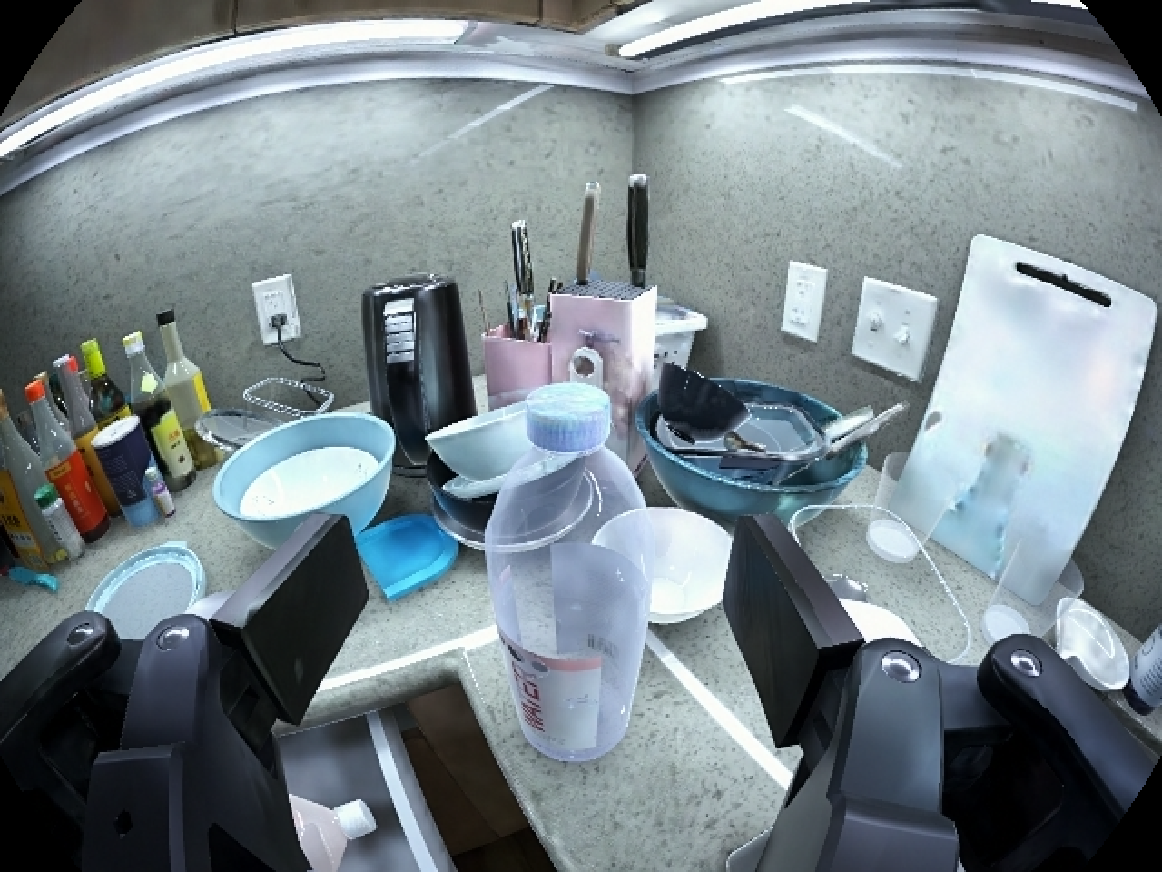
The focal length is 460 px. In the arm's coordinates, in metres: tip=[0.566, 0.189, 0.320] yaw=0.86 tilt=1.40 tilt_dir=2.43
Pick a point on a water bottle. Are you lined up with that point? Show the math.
Water bottle: pixel (554, 613)
Going straight down, the gripper lands at: (569, 826)
Gap right in the picture ≈ -0.003 m
Gap up in the picture ≈ 0.050 m
Picture right, in the arm's axes = (cos(yaw), sin(yaw)) = (cos(0.86), sin(0.86)) = (0.652, 0.758)
Picture up, in the arm's axes = (-sin(yaw), cos(yaw)) = (-0.758, 0.652)
Move = gap right × picture right + gap up × picture up = -0.003 × (0.652, 0.758) + 0.050 × (-0.758, 0.652) = (-0.040, 0.030) m
Target = tip + move = (0.566, 0.189) + (-0.040, 0.030) = (0.526, 0.219) m
Distance to move = √((-0.040)² + 0.030²) = 0.050 m
Lined up (within 0.02 m)? 0.050 ≥ 0.02, so no
